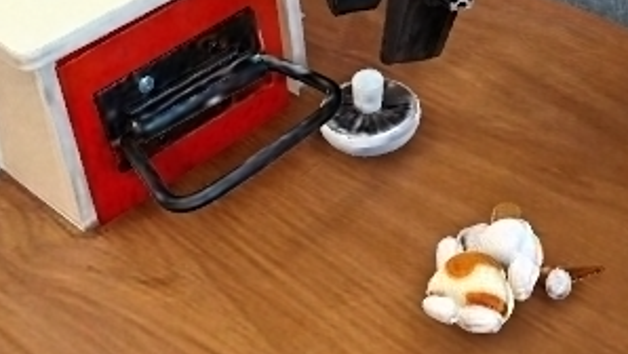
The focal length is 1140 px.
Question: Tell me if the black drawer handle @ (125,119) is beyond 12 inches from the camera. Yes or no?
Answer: Yes.

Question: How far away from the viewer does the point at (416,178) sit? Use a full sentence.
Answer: The point at (416,178) appears at a camera distance of 20.6 inches.

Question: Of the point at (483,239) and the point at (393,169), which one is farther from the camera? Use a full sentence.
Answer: Between the point at (393,169) and the point at (483,239), the more distant from the lens is the point at (393,169).

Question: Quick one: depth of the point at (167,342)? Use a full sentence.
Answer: The scene depth at the point at (167,342) is 18.3 inches.

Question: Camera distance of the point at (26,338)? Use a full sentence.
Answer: From where the picture was taken, the point at (26,338) is about 18.6 inches away.

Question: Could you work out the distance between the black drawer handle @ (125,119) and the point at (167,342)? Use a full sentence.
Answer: distance from the black drawer handle @ (125,119) to the point at (167,342) is roughly 3.9 inches

